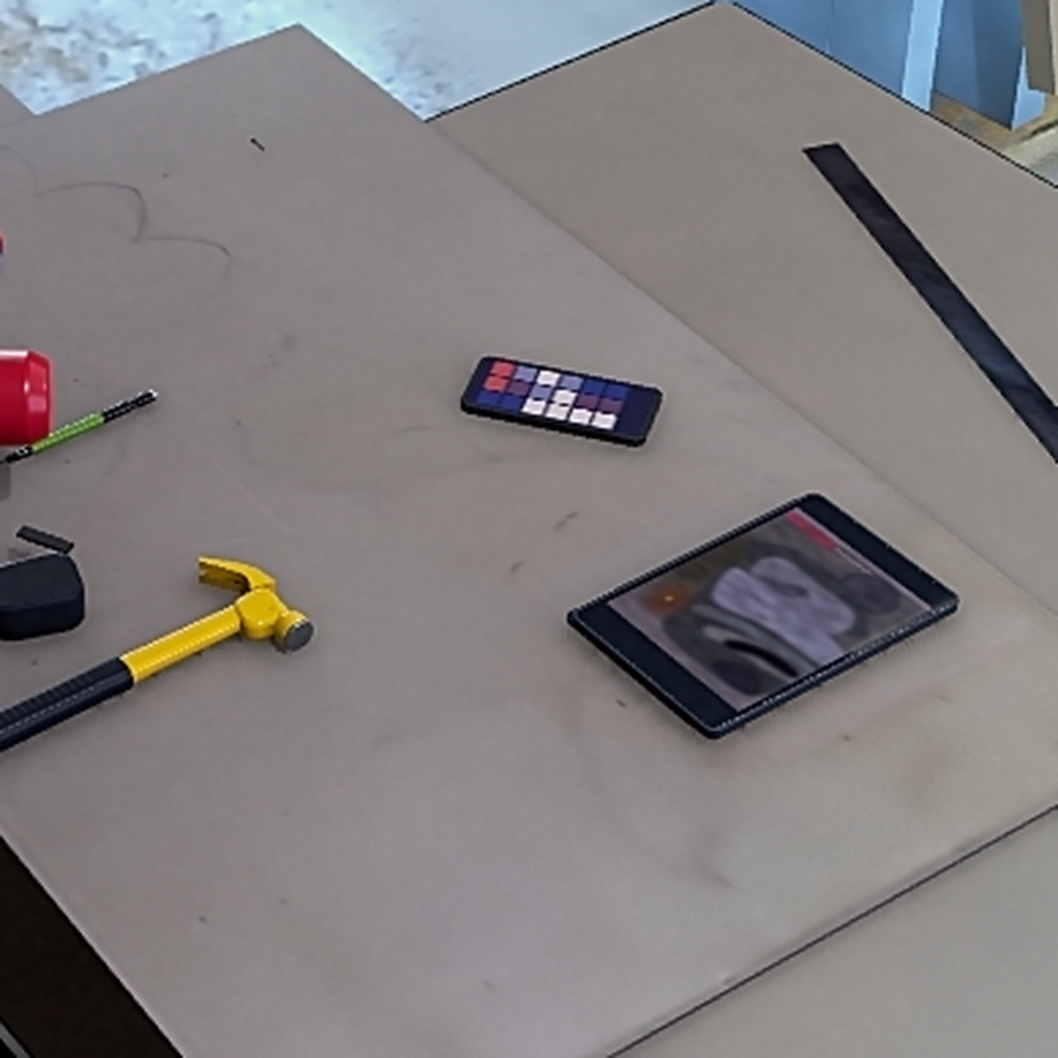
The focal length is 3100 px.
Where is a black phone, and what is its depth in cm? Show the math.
Position in the image: (549, 402)
Opposite edges: (469, 382), (654, 419)
Apparent span = sqrt((654 - 469)**2 + (419 - 382)**2) = 189 px
True span ~ 16.0 cm
Distance = focal length * true span / apparent span = 3100 * 16.0 / 189 = 262.4 cm
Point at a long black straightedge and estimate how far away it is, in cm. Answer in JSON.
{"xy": [983, 336], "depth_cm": 268.1}
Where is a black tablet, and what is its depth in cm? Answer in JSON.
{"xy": [811, 557], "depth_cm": 243.0}
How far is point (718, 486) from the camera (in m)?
2.52
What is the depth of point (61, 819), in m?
2.25
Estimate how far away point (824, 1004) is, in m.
2.09
